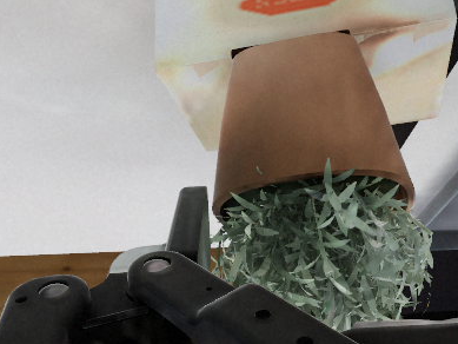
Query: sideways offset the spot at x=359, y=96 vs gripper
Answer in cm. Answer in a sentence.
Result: To line the gripper up with the spot at x=359, y=96, it needs to move 1.4 cm to the right.
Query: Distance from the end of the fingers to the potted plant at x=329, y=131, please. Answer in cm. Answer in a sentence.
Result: Distance from the claw tips to the potted plant at x=329, y=131 is estimated at 5.4 cm.
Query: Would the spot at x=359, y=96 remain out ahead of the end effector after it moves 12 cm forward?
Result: no
